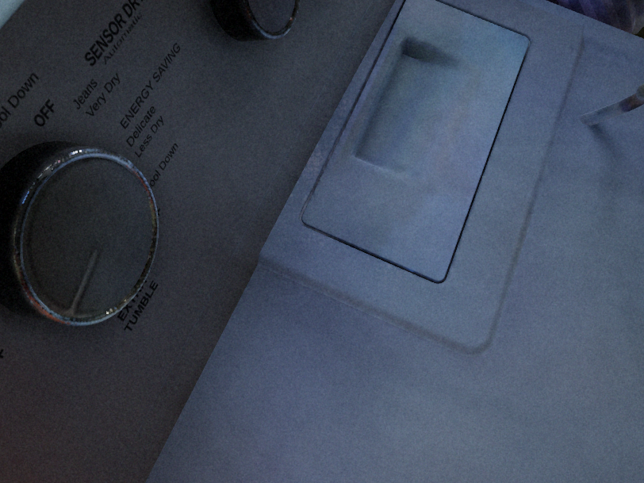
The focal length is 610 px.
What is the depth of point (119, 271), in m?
0.238
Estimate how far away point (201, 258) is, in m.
0.311
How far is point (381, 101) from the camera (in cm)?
42.3
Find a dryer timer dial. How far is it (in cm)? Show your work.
Location: (101, 250)
Endpoints: (48, 322), (84, 144)
Apparent span = sqrt((84 - 48)**2 + (322 - 144)**2) = 182 px
Real span ~ 6.4 cm
Depth = focal length * real span / apparent span = 610 * 6.4 / 182 = 21.5 cm
